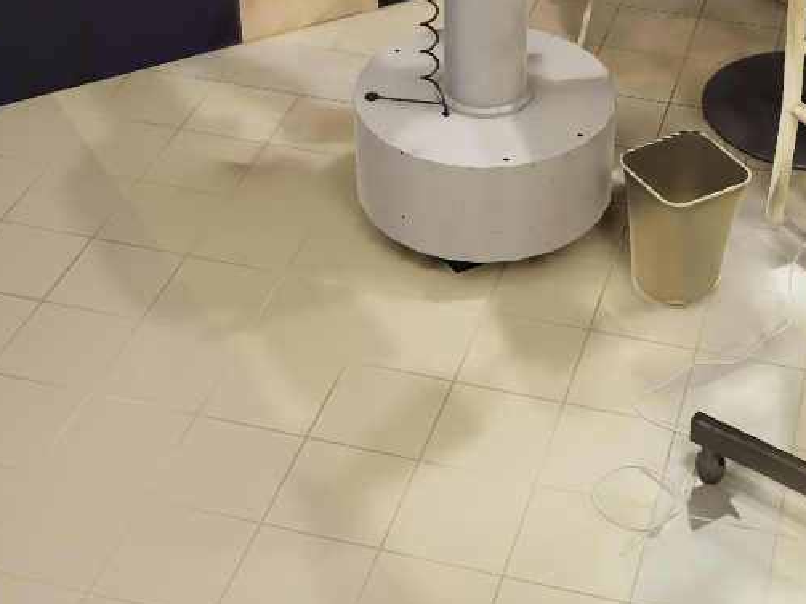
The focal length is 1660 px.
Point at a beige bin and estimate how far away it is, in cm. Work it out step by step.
Location: (697, 218)
Endpoints: (681, 131), (700, 305)
Size in the image = √((700 − 681)² + (305 − 131)²) = 175 px
Physical size ≈ 32.9 cm
Depth = focal length × physical size ÷ size in the image = 1660 × 32.9 ÷ 175 = 312.1 cm
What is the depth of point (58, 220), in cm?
329.8
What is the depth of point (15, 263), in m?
3.180
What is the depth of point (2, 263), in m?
3.179
